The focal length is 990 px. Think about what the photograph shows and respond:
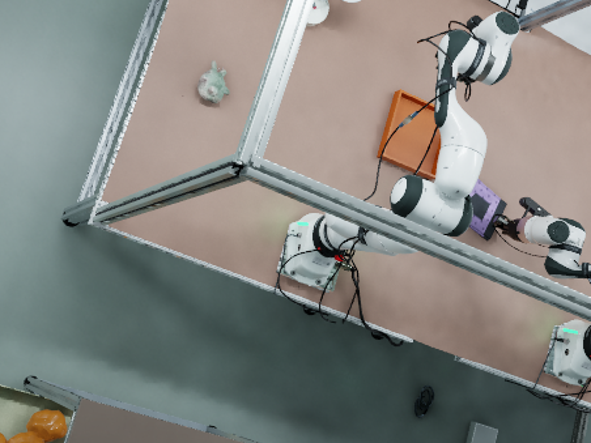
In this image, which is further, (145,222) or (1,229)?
(1,229)

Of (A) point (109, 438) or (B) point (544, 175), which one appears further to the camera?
(B) point (544, 175)

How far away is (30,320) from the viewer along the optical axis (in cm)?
346.1

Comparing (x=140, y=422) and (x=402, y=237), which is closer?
(x=402, y=237)

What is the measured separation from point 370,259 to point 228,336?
0.814m

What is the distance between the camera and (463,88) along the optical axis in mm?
3373

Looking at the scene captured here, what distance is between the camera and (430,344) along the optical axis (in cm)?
324.4

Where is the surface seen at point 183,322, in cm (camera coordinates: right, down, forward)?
(-41.3, 37.2, 368.1)

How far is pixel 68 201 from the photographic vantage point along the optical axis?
3.544 m

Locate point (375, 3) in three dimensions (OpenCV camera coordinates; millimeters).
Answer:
(265, -719, 3259)

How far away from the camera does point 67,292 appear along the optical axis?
3.519m

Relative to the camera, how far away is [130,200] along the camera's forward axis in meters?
2.476

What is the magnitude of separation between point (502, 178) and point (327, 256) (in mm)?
814

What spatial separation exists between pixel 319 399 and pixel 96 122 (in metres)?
1.360

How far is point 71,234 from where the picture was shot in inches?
139.34

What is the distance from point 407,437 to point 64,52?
2.007m

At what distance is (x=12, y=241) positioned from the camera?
3.456 metres

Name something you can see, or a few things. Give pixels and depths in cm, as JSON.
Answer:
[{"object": "green plush toy", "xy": [211, 82], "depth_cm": 294.1}]
